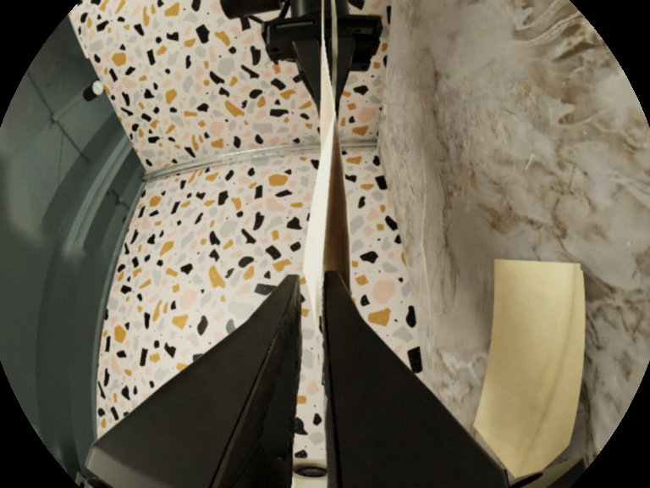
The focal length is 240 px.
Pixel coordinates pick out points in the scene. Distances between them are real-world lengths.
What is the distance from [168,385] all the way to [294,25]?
0.22 m

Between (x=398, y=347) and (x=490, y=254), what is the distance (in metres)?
0.33

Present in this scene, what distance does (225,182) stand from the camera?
737 mm

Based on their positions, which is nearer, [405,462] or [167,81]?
[405,462]

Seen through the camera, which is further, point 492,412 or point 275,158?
point 275,158

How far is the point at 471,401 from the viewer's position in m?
0.22

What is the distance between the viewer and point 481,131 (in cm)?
20.0

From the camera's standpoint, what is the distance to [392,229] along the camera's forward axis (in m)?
0.61

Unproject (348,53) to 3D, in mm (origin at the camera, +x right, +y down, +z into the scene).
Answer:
(18, -147, 142)

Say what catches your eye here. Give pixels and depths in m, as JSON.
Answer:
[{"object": "letter", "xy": [326, 252], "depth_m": 0.147}, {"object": "yellow envelope", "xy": [546, 354], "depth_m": 0.118}]

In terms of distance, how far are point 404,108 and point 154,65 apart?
738 mm

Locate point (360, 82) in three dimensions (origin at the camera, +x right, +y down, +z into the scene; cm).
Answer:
(10.4, -46.7, 57.5)

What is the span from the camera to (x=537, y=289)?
5.55 inches

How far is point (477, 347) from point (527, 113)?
259 mm

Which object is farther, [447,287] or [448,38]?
[447,287]

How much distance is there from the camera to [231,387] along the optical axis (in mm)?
30

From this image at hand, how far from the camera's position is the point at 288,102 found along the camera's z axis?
0.63 m

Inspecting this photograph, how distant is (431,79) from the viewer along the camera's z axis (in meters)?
0.28
